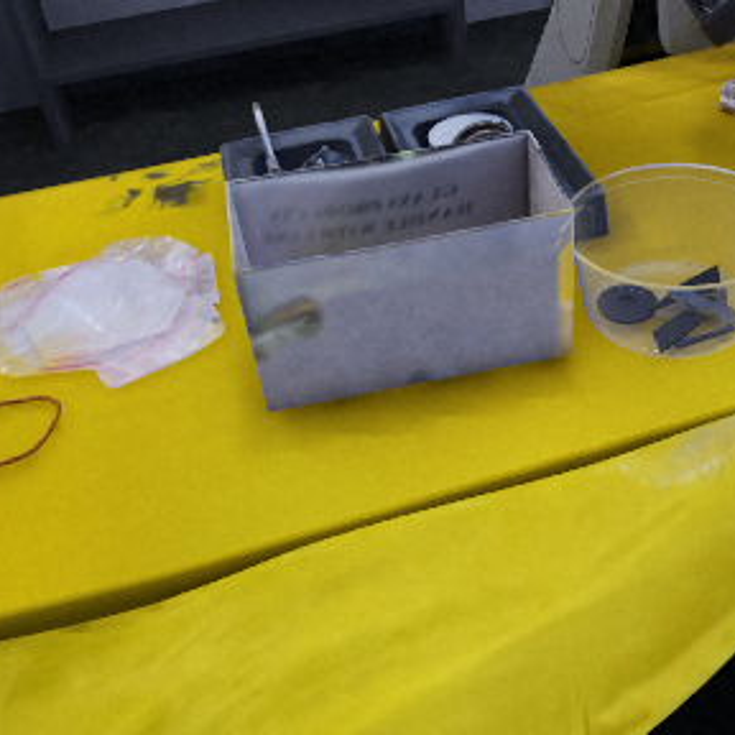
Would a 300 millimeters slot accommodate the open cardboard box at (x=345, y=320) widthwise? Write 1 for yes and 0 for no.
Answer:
1
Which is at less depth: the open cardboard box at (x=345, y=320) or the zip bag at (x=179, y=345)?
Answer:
open cardboard box
